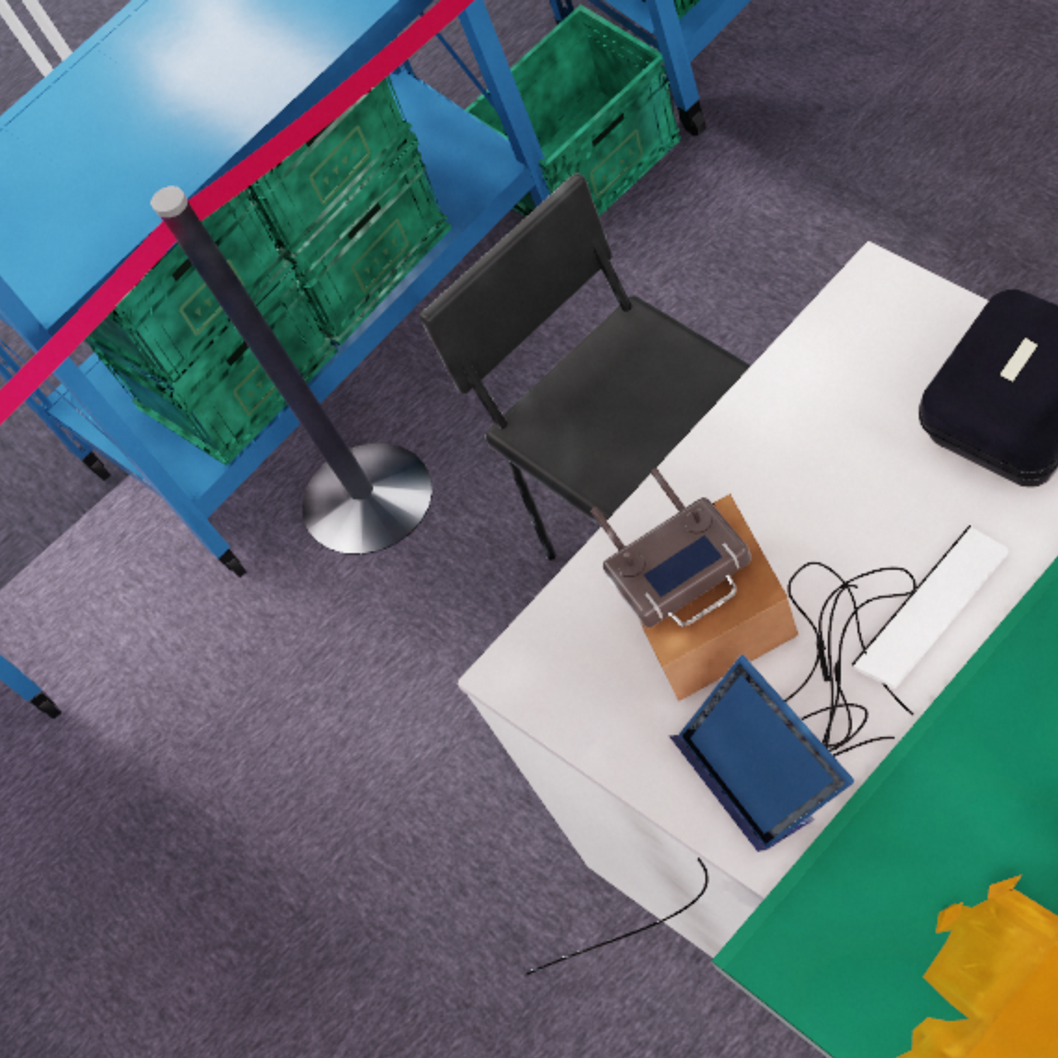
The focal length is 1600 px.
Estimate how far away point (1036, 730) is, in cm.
218.3
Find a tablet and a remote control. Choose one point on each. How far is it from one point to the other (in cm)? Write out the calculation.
Tablet: at (767, 754), depth: about 216.3 cm
Remote control: at (678, 555), depth: about 226.9 cm
Offset in the image plane: about 30.5 cm
Depth offset = 226.9 - 216.3 = 10.6 cm
Straight-line distance = sqrt(offset in the image plane^2 + depth offset^2) = sqrt(30.5^2 + 10.6^2) = 32.3 cm
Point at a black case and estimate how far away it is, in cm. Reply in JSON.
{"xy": [1016, 355], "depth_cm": 238.4}
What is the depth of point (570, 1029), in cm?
290.9
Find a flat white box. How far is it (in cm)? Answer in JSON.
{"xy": [893, 652], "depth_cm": 228.7}
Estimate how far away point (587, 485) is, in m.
2.893
